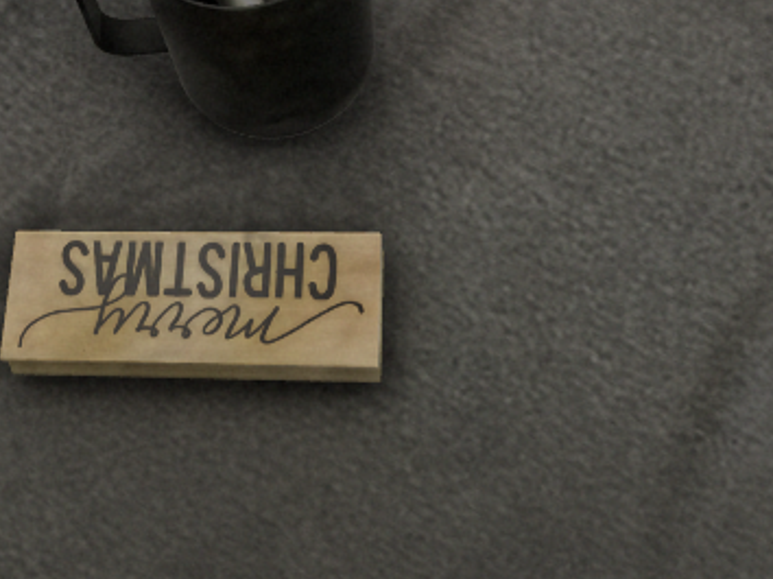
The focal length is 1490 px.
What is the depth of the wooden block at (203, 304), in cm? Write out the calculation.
Real span: about 13.6 cm
Edge pixels: (6, 300), (381, 308)
Apparent span = sqrt((381 - 6)^2 + (308 - 300)^2) = 375 px
Depth = focal length * real span / apparent span = 1490 * 13.6 / 375 = 54.0 cm
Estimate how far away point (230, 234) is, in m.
0.539
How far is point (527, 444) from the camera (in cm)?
51.5
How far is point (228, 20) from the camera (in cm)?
49.0
